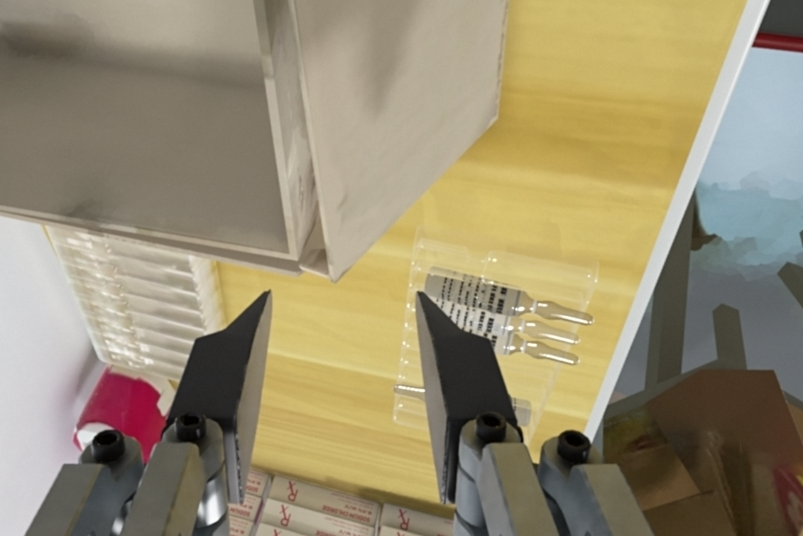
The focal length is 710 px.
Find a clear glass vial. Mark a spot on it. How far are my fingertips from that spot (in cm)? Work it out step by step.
Where the fingertips would meet: at (343, 298), depth ≈ 18.5 cm
Clear glass vial: at (479, 295), depth ≈ 39.6 cm
Ahead = object depth - fingertip depth = 39.6 - 18.5 = 21.1 cm
Right of the fingertips ≈ 7.4 cm
Down from the fingertips ≈ 2.4 cm
Straight-line distance = sqrt(ahead^2 + right^2 + down^2) = sqrt(21.1^2 + 7.4^2 + 2.4^2) = 22.5 cm
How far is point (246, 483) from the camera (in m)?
0.137
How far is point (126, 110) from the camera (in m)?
0.343
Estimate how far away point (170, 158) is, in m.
0.315
